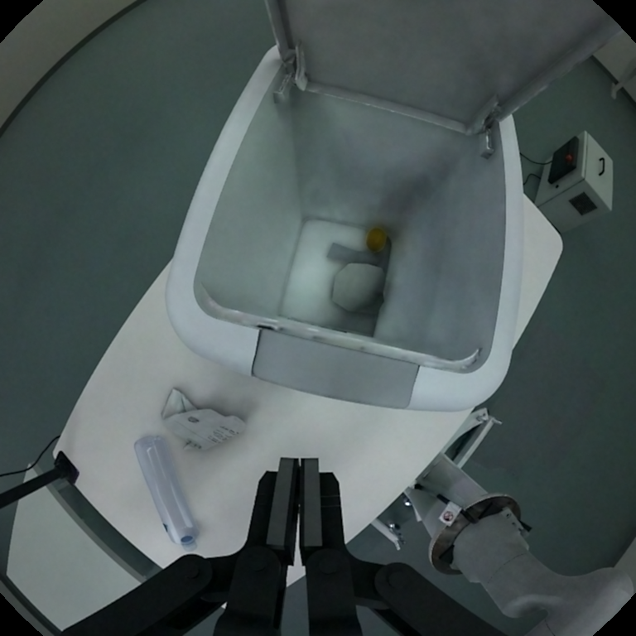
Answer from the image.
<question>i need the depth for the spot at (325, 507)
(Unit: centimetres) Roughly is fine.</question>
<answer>about 8 centimeters</answer>
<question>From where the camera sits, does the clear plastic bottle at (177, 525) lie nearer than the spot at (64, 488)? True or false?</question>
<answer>true</answer>
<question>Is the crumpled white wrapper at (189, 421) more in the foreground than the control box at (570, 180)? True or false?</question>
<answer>true</answer>
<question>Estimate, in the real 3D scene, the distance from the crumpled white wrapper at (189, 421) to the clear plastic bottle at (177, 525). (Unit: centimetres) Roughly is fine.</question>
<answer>about 21 centimeters</answer>
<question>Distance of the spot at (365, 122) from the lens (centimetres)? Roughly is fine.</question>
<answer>about 22 centimeters</answer>
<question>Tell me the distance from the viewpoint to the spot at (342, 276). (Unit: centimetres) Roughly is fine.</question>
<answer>about 44 centimeters</answer>
